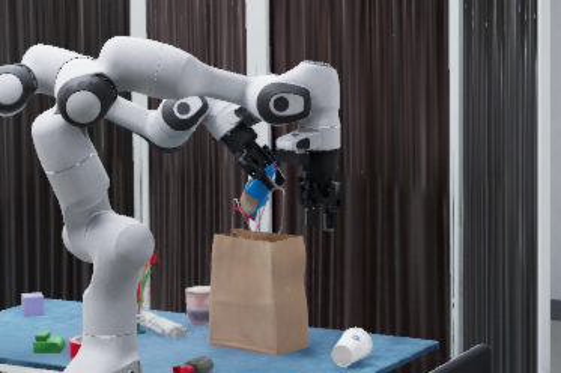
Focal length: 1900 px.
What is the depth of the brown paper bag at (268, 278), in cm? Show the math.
Real span ≈ 22.5 cm
Edge pixels: (210, 277), (303, 280)
Apparent span = √((303 − 210)² + (280 − 277)²) = 93 px
Depth = focal length × real span ÷ apparent span = 1900 × 22.5 ÷ 93 = 459.7 cm
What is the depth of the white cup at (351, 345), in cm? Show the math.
Real span ≈ 9.9 cm
Edge pixels: (331, 356), (368, 337)
Apparent span = √((368 − 331)² + (356 − 337)²) = 42 px
Depth = focal length × real span ÷ apparent span = 1900 × 9.9 ÷ 42 = 447.9 cm
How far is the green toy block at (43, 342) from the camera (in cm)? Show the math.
Real span ≈ 7.3 cm
Edge pixels: (33, 342), (64, 342)
Apparent span = 64 − 33 = 31 px
Depth = focal length × real span ÷ apparent span = 1900 × 7.3 ÷ 31 = 447.4 cm
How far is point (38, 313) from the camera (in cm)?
482.8
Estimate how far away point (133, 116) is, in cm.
437.0
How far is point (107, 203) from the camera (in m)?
3.932
